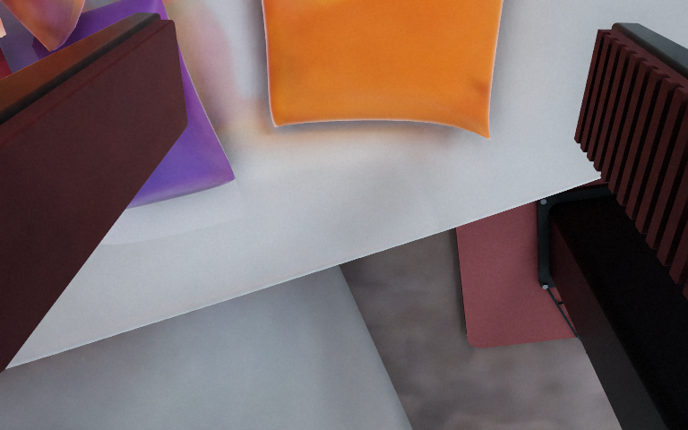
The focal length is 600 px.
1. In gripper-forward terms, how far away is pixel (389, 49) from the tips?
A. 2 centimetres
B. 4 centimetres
A.
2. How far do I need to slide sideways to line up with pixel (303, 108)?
2 centimetres to the left
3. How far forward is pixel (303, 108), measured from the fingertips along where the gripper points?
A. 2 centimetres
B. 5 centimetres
A.
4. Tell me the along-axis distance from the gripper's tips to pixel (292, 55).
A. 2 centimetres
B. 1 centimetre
A.
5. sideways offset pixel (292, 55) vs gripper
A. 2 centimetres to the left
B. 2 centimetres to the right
A.
